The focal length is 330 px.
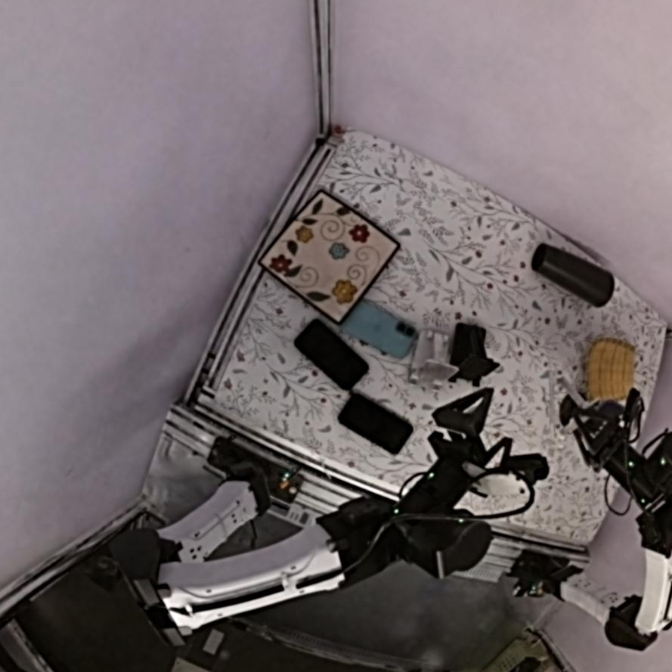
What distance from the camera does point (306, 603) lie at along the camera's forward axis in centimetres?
62.3

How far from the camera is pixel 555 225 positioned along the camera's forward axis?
2.202ft

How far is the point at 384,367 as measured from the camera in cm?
66.2

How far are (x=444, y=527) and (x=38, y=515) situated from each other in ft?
1.73

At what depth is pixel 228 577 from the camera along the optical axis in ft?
0.80

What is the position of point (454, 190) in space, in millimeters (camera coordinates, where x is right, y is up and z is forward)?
(274, 333, 686)

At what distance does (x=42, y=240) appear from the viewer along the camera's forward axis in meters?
0.20

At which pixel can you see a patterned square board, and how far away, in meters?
(350, 258), 0.664 meters

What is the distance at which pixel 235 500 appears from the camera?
44.4 centimetres

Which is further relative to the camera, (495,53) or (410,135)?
(410,135)

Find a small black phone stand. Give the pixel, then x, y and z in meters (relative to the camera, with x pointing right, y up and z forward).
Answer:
(476,360), at (0.253, -0.044, 0.564)

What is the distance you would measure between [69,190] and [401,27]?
1.700ft

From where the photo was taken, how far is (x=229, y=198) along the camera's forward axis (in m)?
0.51

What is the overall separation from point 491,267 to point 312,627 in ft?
3.21

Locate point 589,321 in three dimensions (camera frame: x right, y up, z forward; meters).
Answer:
(0.641, 0.036, 0.673)

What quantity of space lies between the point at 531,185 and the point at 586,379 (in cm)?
46.3

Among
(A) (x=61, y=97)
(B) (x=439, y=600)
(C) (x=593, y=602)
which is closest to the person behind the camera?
(A) (x=61, y=97)

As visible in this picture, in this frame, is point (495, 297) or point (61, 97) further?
point (495, 297)

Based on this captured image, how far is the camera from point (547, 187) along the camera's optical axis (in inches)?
22.36

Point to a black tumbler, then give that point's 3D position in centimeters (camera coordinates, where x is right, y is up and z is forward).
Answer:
[590,287], at (57.3, 10.8, 59.4)
